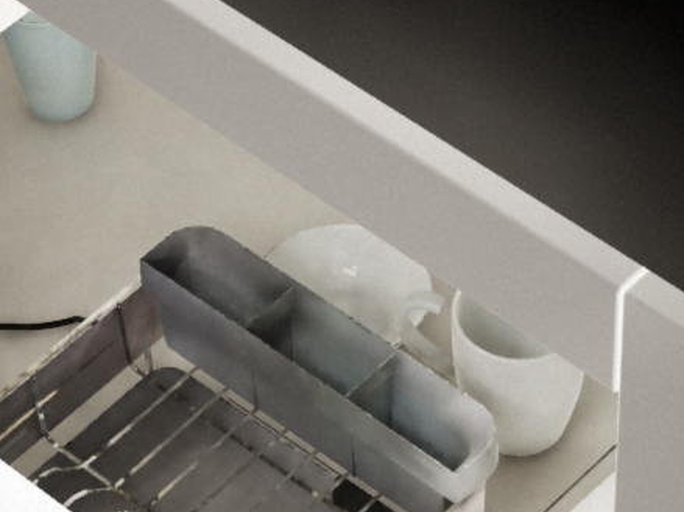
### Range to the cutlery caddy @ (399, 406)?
Approximately 242 cm.

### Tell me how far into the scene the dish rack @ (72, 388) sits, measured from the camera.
Around 249 cm.

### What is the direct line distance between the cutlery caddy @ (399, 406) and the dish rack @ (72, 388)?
The distance is about 25 cm.

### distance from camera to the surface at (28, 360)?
Maybe 260 cm.

